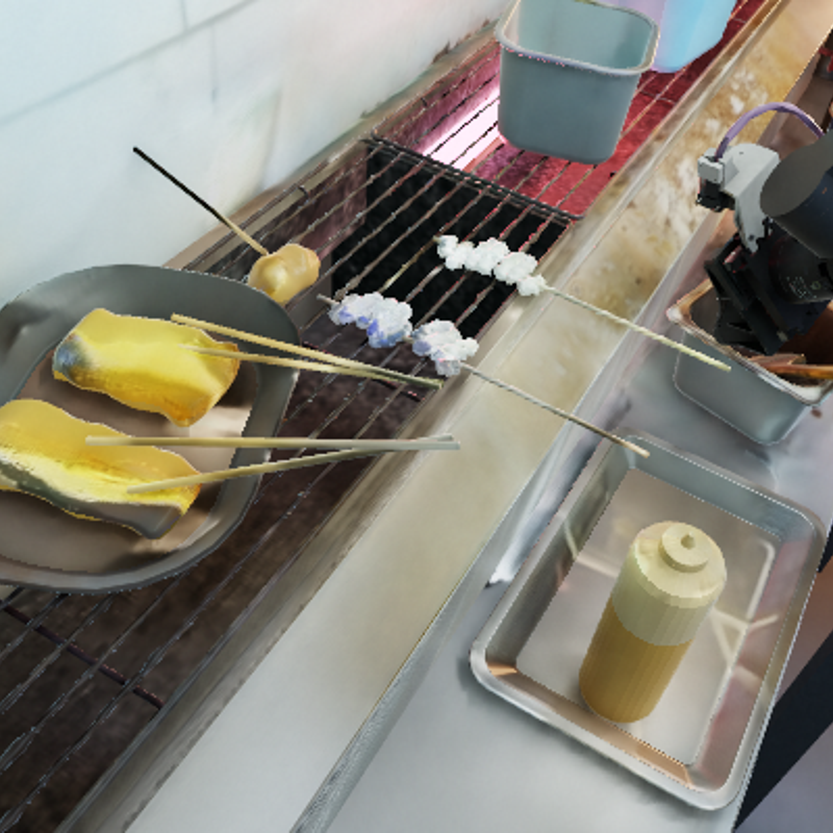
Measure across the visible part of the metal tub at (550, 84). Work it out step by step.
Physical size ≈ 11.7 cm
Edges: (500, 61), (634, 92)
Size in pixels = √((634 − 500)² + (92 − 61)²) = 138 px
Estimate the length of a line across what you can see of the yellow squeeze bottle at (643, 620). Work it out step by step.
Physical size ≈ 6.4 cm
Edges: (606, 602), (691, 644)
Size in pixels = √((691 − 606)² + (644 − 602)²) = 95 px
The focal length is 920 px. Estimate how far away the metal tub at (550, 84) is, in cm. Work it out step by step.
Distance from the camera = focal length × physical size / size in pixels = 920 × 11.7 / 138 = 78.0 cm
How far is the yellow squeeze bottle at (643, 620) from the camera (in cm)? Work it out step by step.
Distance from the camera = focal length × physical size / size in pixels = 920 × 6.4 / 95 = 62.0 cm
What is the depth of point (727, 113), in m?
1.008
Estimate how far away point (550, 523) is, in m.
0.823
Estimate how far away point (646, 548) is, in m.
0.603
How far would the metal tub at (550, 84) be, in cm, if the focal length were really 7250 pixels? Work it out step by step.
Distance from the camera = focal length × physical size / size in pixels = 7250 × 11.7 / 138 = 614.7 cm
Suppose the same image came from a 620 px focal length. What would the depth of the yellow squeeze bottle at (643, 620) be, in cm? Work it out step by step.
Distance from the camera = focal length × physical size / size in pixels = 620 × 6.4 / 95 = 41.8 cm
